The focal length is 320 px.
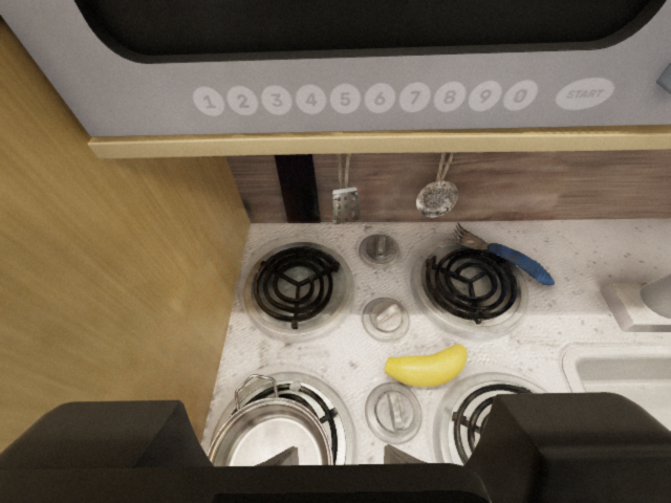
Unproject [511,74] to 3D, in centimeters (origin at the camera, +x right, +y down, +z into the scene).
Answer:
(7.7, -7.7, 14.0)

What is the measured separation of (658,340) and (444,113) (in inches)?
14.91

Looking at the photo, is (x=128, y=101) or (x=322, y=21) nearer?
(x=322, y=21)

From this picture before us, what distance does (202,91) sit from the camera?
0.15 metres

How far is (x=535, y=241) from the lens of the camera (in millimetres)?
420

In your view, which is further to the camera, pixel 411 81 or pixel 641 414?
pixel 411 81

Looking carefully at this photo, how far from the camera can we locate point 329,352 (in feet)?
1.12

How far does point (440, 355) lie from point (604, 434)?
28.7cm

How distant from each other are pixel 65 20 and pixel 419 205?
32.2 cm

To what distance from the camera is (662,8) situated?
12.0cm

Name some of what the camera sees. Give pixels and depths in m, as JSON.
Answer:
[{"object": "hanging strainer ladle", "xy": [433, 184], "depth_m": 0.355}, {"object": "stove knob", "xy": [387, 322], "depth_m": 0.347}, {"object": "hanging slotted turner", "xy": [350, 217], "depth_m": 0.373}, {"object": "yellow banana", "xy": [424, 367], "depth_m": 0.299}]

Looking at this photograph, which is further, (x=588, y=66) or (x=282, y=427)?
(x=282, y=427)

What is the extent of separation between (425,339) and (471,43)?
0.28 m

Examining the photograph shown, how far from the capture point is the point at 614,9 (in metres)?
0.13

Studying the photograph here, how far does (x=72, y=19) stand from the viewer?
0.409 feet

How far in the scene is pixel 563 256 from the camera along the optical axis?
40.4 centimetres

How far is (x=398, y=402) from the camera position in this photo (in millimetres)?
292

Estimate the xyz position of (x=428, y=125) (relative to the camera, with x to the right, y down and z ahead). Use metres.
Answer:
(0.046, -0.063, 0.159)
